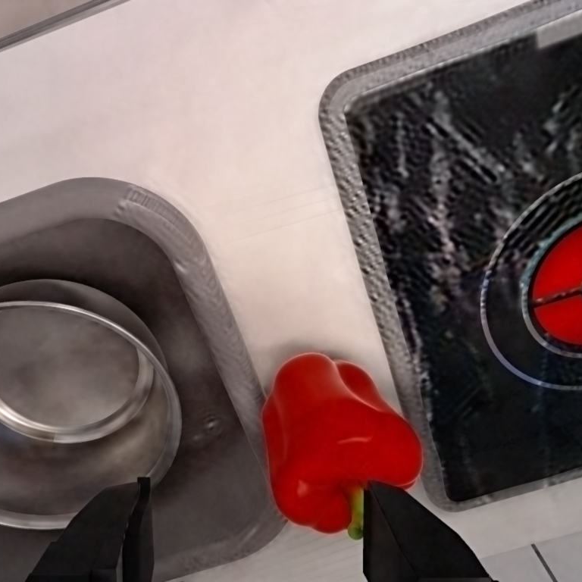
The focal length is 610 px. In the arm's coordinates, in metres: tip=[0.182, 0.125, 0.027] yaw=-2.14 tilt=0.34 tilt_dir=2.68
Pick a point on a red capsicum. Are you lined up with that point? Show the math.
Red capsicum: at (316, 483)
Spot straight below the gripper: (239, 366)
Gap right in the picture ≈ 0.022 m
Gap up in the picture ≈ -0.013 m
Picture right, in the arm's axes = (cos(yaw), sin(yaw)) = (cos(-2.14), sin(-2.14)) = (-0.539, -0.842)
Picture up, in the arm's axes = (-sin(yaw), cos(yaw)) = (0.842, -0.539)
Move = gap right × picture right + gap up × picture up = 0.022 × (-0.539, -0.842) + (-0.013) × (0.842, -0.539) = (-0.023, -0.012) m
New position = tip + move = (0.182, 0.125) + (-0.023, -0.012) = (0.159, 0.113) m
Length of the move = √((-0.023)² + (-0.012)²) = 0.026 m
Lined up (within 0.02 m)? 0.026 ≥ 0.02, so no
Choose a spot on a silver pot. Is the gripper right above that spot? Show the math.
Silver pot: at (54, 406)
Spot straight below the gripper: (239, 366)
Gap right in the picture ≈ -0.088 m
Gap up in the picture ≈ -0.057 m
Picture right, in the arm's axes = (cos(yaw), sin(yaw)) = (cos(-2.14), sin(-2.14)) = (-0.539, -0.842)
Picture up, in the arm's axes = (-sin(yaw), cos(yaw)) = (0.842, -0.539)
Move = gap right × picture right + gap up × picture up = -0.088 × (-0.539, -0.842) + (-0.057) × (0.842, -0.539) = (-0.001, 0.105) m
New position = tip + move = (0.182, 0.125) + (-0.001, 0.105) = (0.181, 0.230) m
Length of the move = √((-0.001)² + 0.105²) = 0.105 m
Lined up (within 0.02 m)? 0.105 ≥ 0.02, so no
